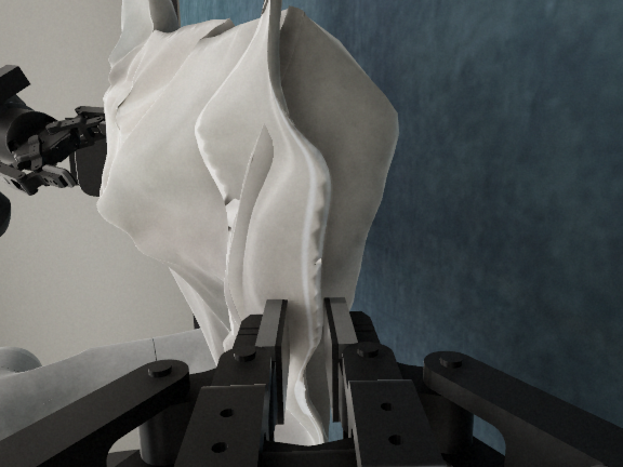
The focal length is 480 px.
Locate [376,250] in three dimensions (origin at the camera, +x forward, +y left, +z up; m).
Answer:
(0.365, -0.050, -0.013)

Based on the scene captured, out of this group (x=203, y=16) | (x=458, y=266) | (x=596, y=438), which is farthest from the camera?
(x=203, y=16)

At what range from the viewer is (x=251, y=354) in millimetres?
111

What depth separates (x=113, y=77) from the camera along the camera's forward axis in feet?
1.13

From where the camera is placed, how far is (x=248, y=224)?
0.16m

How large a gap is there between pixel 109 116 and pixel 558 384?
0.885 ft

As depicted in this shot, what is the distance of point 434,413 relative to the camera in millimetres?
105

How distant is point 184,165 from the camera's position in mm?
186

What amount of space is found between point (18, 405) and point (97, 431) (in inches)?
21.26

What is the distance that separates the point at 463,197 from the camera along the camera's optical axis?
0.884 feet

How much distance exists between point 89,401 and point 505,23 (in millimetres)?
235

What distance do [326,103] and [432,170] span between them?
0.17 m

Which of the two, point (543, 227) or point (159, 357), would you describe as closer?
point (543, 227)

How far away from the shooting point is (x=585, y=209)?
0.654 feet

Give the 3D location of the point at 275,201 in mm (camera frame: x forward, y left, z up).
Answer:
(145, 11, 10)

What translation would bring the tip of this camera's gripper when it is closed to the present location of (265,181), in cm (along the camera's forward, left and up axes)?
(-0.2, 1.3, 4.8)

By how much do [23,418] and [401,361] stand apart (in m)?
0.43

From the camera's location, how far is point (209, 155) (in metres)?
0.16

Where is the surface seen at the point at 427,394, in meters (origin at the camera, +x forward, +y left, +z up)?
(0.105, -0.025, -0.035)

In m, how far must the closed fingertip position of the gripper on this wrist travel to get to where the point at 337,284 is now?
0.03

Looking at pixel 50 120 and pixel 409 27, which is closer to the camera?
pixel 409 27

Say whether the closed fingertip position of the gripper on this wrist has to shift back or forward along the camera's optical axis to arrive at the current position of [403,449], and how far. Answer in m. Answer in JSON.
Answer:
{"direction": "back", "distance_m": 0.080}

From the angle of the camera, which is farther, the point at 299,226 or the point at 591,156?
the point at 591,156

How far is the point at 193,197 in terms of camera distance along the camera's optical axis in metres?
0.19

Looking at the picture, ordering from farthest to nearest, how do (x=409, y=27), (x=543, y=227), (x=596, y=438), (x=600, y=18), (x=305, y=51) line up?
1. (x=409, y=27)
2. (x=543, y=227)
3. (x=600, y=18)
4. (x=305, y=51)
5. (x=596, y=438)

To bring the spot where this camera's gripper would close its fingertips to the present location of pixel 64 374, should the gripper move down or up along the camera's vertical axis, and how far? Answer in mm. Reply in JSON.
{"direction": "down", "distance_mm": 135}

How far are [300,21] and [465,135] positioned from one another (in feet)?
0.51
